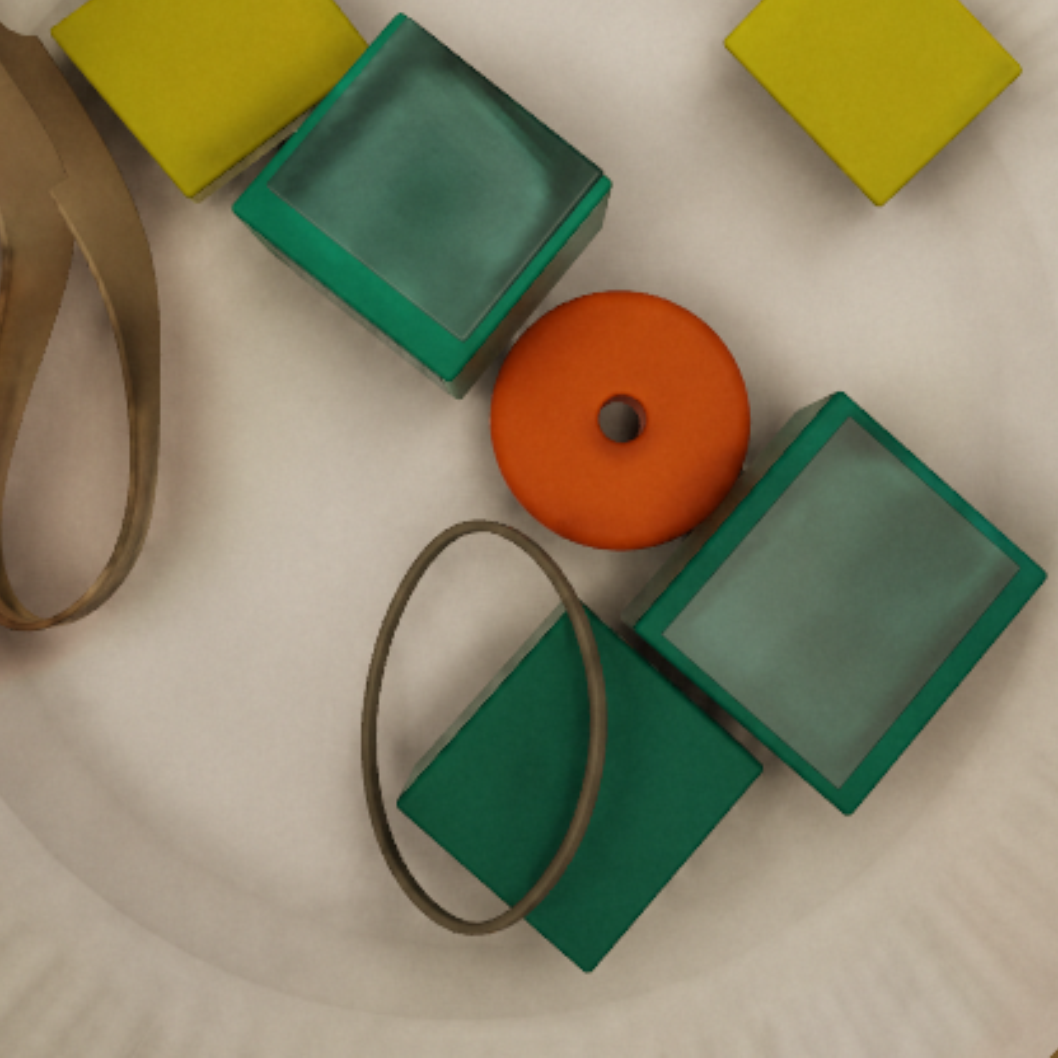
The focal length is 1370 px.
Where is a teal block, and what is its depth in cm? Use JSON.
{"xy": [436, 151], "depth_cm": 17.2}
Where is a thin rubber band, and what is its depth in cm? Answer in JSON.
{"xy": [520, 906], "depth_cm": 16.3}
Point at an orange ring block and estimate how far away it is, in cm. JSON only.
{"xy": [649, 336], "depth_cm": 18.7}
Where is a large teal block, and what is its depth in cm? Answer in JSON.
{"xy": [792, 611], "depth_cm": 17.1}
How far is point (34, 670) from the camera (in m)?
0.19
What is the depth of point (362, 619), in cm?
19.3
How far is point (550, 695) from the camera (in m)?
0.17
